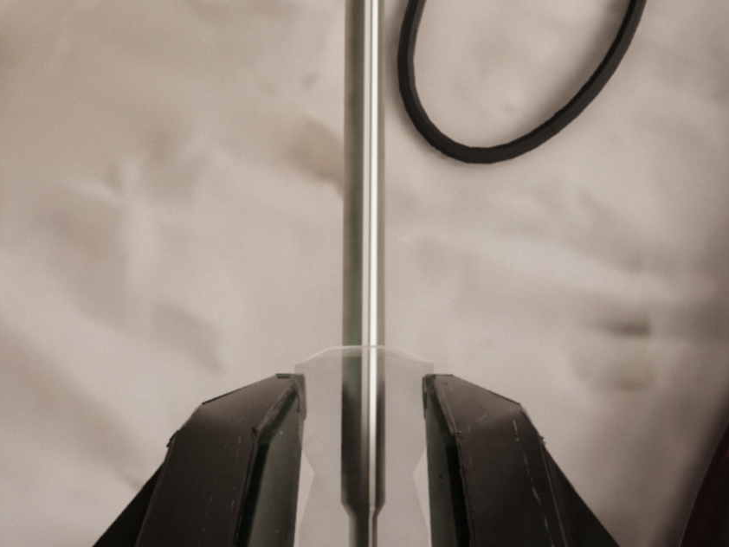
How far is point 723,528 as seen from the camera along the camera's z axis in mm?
149

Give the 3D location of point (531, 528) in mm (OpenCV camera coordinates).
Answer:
(12, 19, 69)

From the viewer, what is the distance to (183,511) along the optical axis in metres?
0.07

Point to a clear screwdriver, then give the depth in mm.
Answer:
(385,520), 97 mm

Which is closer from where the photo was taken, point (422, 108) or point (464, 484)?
point (464, 484)

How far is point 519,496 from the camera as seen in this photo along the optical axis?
7.3 cm

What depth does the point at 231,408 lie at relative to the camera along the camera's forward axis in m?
0.09

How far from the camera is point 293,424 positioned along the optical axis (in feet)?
0.33

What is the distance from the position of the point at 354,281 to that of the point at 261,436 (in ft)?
0.09

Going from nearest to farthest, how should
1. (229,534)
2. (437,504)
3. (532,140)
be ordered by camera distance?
(229,534)
(437,504)
(532,140)

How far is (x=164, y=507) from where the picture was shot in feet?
0.24

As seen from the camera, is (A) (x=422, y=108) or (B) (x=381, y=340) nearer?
(B) (x=381, y=340)

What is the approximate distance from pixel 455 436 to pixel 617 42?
12.0cm

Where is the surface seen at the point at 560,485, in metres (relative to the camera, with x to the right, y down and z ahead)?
(0.018, 0.019, 0.084)

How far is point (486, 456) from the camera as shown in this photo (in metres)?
0.08

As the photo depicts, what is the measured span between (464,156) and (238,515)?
0.12 metres

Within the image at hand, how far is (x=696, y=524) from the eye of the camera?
153 mm

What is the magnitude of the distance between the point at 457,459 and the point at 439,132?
0.11m
